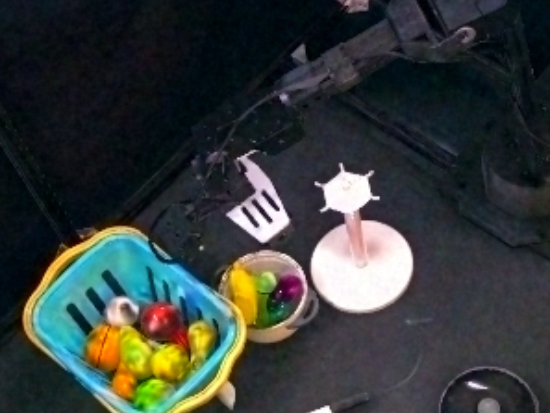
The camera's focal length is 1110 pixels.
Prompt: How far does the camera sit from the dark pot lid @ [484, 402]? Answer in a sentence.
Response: The dark pot lid @ [484, 402] lies at roughly 4.3 feet from the camera.

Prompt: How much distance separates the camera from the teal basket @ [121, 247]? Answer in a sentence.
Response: The camera sees the teal basket @ [121, 247] at a depth of 4.7 feet.

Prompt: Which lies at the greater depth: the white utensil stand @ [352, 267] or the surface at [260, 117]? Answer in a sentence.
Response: Depth comparison of the white utensil stand @ [352, 267] and the surface at [260, 117]: the farther is the white utensil stand @ [352, 267].

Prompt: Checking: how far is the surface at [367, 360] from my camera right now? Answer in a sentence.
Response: In this image, the depth of the surface at [367, 360] is roughly 4.7 feet.

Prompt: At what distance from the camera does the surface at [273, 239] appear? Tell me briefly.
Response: The surface at [273, 239] sits 4.3 feet from the camera.

